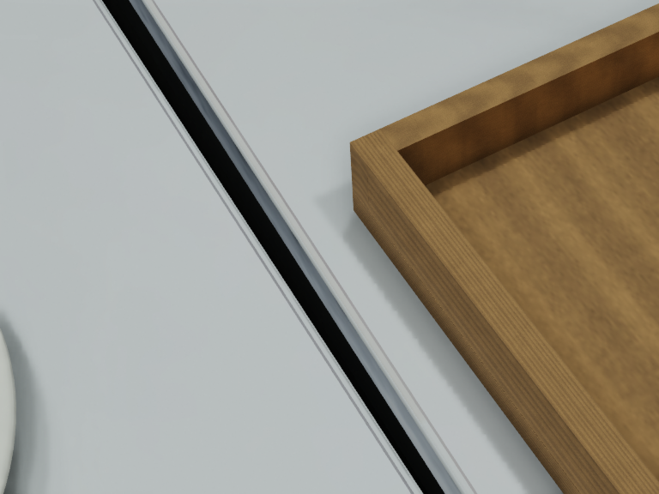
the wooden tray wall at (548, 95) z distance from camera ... 36.0 cm
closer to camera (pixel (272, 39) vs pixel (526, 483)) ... pixel (526, 483)
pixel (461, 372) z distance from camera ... 33.7 cm
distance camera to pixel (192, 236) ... 36.5 cm
